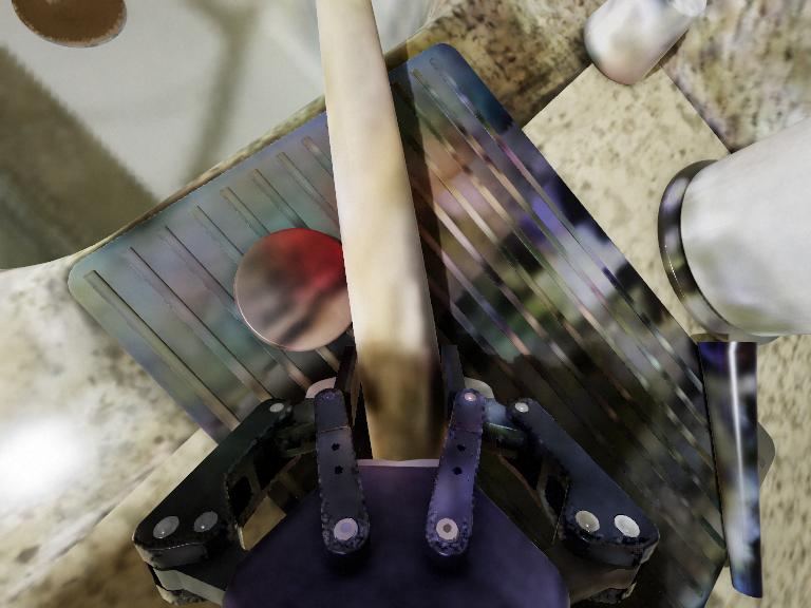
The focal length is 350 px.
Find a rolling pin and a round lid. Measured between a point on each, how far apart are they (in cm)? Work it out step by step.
Rolling pin: pixel (387, 200), depth ≈ 16.2 cm
Round lid: pixel (287, 270), depth ≈ 18.9 cm
Difference across the image ≈ 6.3 cm
Depth difference = 18.9 - 16.2 = 2.7 cm
Straight-line distance = √(difference across the image² + depth difference²) = √(6.3² + 2.7²) = 6.9 cm
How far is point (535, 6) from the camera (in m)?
0.30
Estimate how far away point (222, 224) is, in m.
0.19
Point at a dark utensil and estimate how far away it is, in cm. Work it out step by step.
Position in the image: (741, 514)
Edges: (727, 342), (733, 587)
Span in pixels = √((733 - 727)² + (587 - 342)²) = 245 px
Actual span ≈ 17.3 cm
Distance from the camera = focal length × actual span / span in pixels = 350 × 17.3 / 245 = 24.7 cm
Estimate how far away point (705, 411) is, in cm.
27.0
